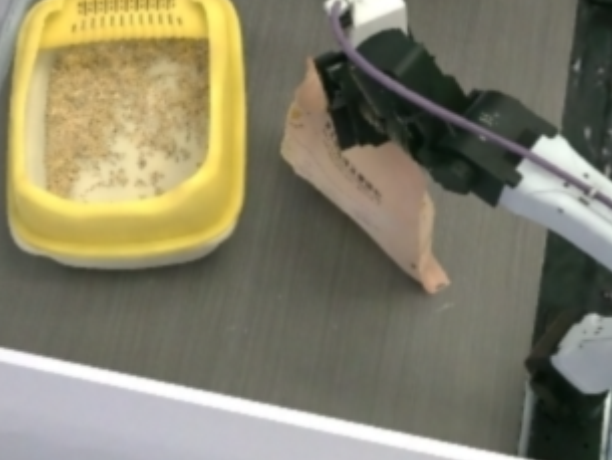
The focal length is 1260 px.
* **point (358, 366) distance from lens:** 144 cm
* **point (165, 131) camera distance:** 156 cm
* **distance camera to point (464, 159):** 103 cm
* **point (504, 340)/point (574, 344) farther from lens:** Point (504, 340)
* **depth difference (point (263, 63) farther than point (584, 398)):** 32 cm
